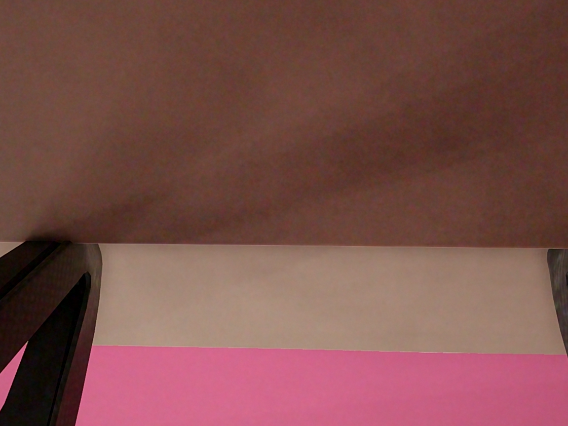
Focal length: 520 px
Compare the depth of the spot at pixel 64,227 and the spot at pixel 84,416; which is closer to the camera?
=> The closer one is the spot at pixel 64,227.
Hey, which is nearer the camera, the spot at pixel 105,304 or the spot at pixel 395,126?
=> The spot at pixel 395,126 is closest.
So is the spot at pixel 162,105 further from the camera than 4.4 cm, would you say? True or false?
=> True
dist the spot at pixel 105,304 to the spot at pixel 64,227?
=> I'd say 5.4 cm.
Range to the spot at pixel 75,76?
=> That's 6.9 cm.
